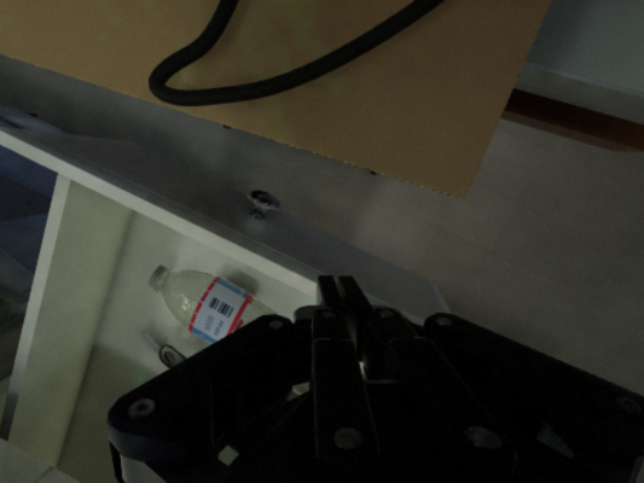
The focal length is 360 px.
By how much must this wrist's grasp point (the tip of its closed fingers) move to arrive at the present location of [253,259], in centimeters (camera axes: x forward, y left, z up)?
(7.1, 5.3, 1.4)

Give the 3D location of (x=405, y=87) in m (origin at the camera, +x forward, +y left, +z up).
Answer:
(0.160, -0.036, 0.067)

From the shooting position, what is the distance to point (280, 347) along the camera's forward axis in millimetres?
114

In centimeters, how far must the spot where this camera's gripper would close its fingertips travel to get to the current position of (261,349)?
6.9

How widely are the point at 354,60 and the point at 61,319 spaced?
36.1cm

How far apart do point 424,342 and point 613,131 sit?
0.184 m

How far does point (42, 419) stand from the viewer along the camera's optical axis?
385 millimetres

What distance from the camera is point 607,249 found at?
103.2cm

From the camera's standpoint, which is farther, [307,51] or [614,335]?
[614,335]

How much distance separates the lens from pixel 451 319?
0.124m

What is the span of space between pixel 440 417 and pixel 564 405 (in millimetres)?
35

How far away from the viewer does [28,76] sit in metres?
1.117

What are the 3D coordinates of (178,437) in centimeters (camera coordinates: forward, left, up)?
(7.1, 2.9, -4.0)

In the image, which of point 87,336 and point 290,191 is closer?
point 87,336

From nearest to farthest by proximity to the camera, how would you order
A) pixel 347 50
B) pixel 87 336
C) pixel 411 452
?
pixel 411 452 < pixel 347 50 < pixel 87 336

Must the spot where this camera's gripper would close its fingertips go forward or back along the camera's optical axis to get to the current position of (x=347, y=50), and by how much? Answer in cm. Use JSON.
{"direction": "back", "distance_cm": 2.0}

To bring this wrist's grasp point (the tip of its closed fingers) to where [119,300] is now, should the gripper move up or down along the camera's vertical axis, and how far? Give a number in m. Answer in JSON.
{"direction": "down", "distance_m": 0.042}

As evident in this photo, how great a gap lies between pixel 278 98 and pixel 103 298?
1.153 ft

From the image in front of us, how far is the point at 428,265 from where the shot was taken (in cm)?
109.6

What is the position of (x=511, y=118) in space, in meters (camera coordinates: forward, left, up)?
(0.225, -0.113, 0.074)

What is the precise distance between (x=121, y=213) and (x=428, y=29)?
0.330 m

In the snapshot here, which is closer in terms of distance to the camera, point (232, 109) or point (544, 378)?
point (544, 378)

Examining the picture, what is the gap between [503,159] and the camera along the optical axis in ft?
3.323

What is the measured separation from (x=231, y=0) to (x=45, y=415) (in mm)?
470

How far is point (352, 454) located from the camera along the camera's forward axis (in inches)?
2.55

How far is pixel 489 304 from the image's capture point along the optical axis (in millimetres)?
1100

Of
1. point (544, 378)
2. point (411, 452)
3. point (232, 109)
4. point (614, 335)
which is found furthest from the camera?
point (614, 335)
